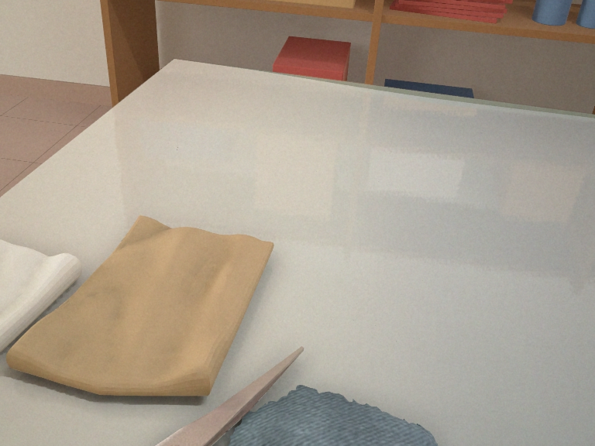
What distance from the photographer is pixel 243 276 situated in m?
0.271

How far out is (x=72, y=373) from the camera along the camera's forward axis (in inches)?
8.84

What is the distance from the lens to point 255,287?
276 millimetres

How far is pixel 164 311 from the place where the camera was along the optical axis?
0.822ft

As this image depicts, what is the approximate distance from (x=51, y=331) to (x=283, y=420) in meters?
0.099

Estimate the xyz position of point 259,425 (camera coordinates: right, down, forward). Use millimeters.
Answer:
(-13, 69, 208)

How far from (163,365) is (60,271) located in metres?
0.071

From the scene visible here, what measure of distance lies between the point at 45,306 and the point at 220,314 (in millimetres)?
76

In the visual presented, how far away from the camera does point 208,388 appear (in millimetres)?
223

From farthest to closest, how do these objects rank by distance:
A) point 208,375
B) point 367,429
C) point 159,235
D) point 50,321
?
point 159,235 > point 50,321 > point 208,375 > point 367,429

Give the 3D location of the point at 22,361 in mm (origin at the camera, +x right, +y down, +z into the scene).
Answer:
(-102, 52, 226)

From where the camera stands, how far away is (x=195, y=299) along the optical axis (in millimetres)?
263

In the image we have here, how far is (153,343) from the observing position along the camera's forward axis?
23.7 centimetres

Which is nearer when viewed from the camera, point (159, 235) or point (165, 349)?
point (165, 349)

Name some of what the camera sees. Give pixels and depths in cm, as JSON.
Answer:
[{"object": "scissors", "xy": [202, 435], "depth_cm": 20.8}]

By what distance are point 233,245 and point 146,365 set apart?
0.083 m

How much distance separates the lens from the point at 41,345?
0.229 m

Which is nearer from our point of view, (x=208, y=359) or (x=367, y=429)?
(x=367, y=429)
